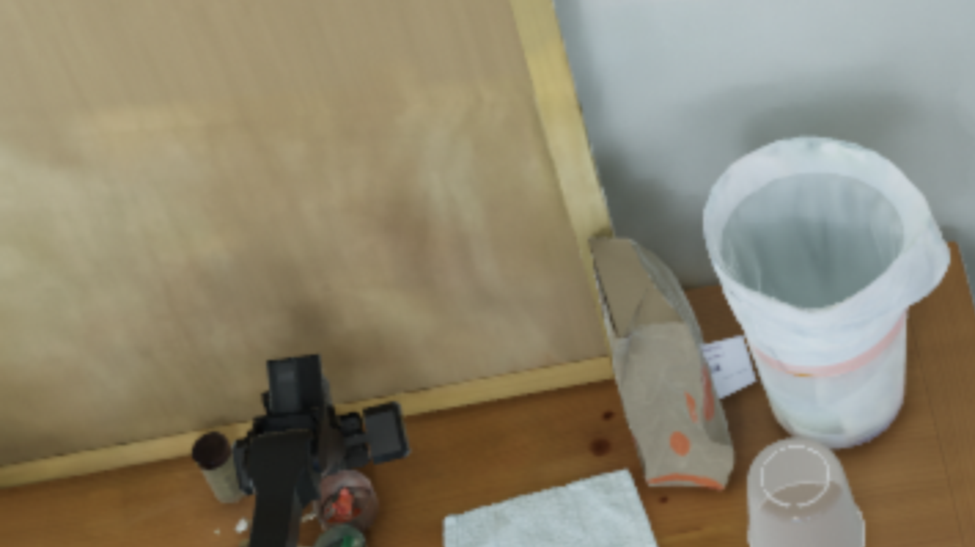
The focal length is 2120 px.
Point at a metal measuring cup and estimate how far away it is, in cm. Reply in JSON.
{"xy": [363, 518], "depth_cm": 241.0}
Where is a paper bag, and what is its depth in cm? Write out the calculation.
Location: (685, 386)
Opposite edges: (661, 261), (706, 486)
Apparent size = √((706 − 661)² + (486 − 261)²) = 229 px
True size ≈ 27.1 cm
Distance from the camera = focal length × true size / apparent size = 2120 × 27.1 / 229 = 250.9 cm
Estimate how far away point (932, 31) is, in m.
2.385
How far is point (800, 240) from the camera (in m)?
2.399
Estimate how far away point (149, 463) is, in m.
2.532
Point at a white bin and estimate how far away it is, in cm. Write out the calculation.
Location: (822, 237)
Opposite edges: (782, 140), (895, 414)
Apparent size = √((895 − 782)² + (414 − 140)²) = 296 px
True size ≈ 34.8 cm
Distance from the camera = focal length × true size / apparent size = 2120 × 34.8 / 296 = 249.2 cm
